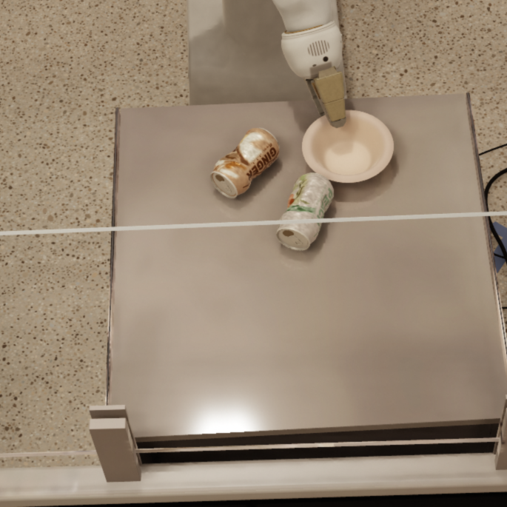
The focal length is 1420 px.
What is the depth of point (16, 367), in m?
3.049
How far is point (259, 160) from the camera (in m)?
2.248
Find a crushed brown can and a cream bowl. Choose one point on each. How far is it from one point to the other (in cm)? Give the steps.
Crushed brown can: pixel (241, 172), depth ≈ 223.0 cm
Cream bowl: pixel (359, 148), depth ≈ 230.9 cm
Offset across the image ≈ 19.6 cm
Depth offset = 230.9 - 223.0 = 7.9 cm
Total distance = sqrt(offset across the image^2 + depth offset^2) = sqrt(19.6^2 + 7.9^2) = 21.1 cm
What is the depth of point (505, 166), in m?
3.273
